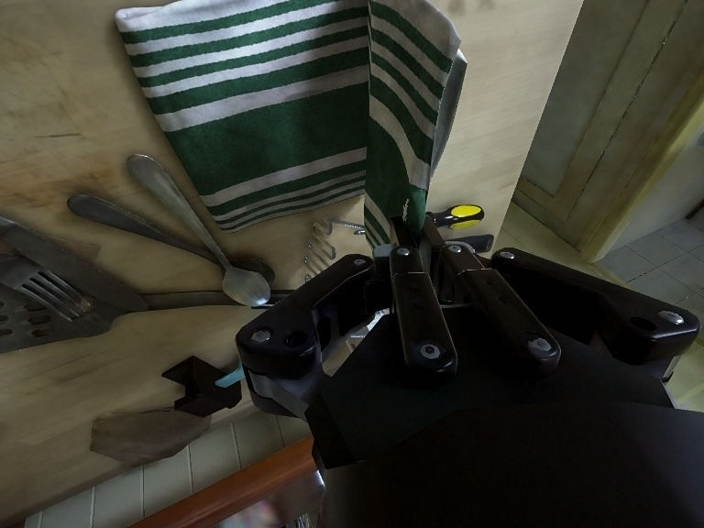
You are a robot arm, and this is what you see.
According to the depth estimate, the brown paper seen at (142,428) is 18.4in from the camera.
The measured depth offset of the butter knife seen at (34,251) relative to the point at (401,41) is 3.8in.
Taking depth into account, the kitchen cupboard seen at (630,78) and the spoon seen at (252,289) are 31.4in apart.
